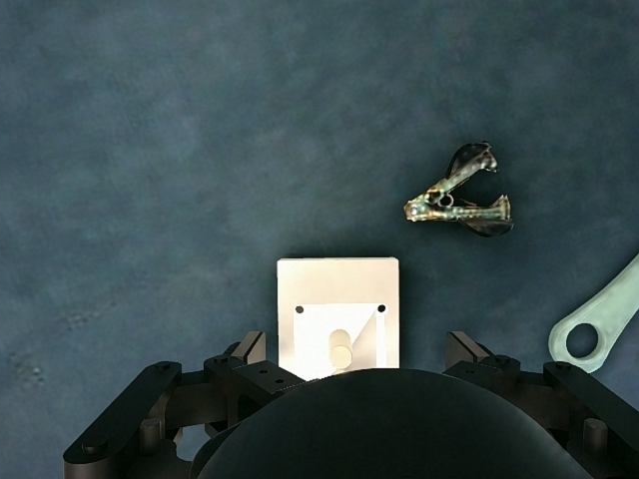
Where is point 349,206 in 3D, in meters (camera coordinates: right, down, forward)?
(0.016, -0.017, 0.200)

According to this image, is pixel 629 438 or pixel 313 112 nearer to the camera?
pixel 629 438

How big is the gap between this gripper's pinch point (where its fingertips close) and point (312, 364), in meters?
0.023

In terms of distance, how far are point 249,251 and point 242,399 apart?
0.309 feet

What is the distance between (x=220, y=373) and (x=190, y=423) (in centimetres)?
2.2

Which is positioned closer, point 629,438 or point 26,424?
point 629,438

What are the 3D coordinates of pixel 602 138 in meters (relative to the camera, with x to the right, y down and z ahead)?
(0.144, -0.051, 0.194)

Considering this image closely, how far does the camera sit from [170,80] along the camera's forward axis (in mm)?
201

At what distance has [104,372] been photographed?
0.683ft

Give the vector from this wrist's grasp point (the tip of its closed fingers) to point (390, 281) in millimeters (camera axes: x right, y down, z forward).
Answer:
(18, -32, 0)

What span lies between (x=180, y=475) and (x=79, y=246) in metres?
0.155

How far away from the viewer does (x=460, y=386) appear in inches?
2.41

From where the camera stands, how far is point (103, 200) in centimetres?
20.5

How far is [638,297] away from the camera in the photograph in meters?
0.191

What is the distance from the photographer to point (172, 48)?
200mm

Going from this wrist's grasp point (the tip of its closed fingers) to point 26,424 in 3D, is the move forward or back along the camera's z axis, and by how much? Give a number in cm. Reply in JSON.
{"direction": "forward", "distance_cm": 2.0}

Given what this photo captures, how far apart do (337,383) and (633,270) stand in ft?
0.659

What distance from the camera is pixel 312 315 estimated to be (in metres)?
0.193

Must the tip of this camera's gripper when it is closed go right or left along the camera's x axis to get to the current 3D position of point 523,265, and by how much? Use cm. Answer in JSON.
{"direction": "right", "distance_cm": 8.8}

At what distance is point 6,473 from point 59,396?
5.0cm

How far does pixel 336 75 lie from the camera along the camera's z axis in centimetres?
19.8

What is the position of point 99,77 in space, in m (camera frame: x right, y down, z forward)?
(-0.110, -0.081, 0.202)

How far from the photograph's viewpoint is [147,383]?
0.124m
